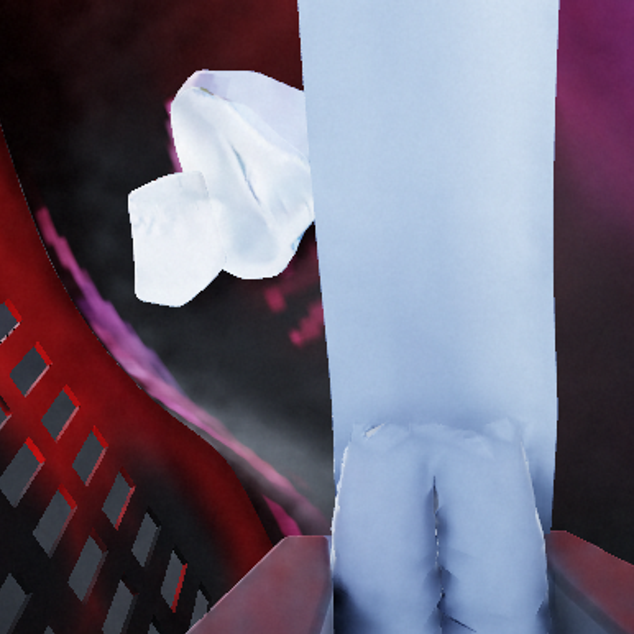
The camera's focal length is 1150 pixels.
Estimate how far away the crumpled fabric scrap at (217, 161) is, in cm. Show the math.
Physical size ≈ 7.1 cm
Opposite edges: (210, 71), (226, 270)
Size in pixels = √((226 - 210)² + (270 - 71)²) = 200 px
Depth = focal length × physical size / size in pixels = 1150 × 7.1 / 200 = 40.8 cm
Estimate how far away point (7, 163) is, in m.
0.53
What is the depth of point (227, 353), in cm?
44.3
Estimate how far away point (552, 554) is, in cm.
9.7
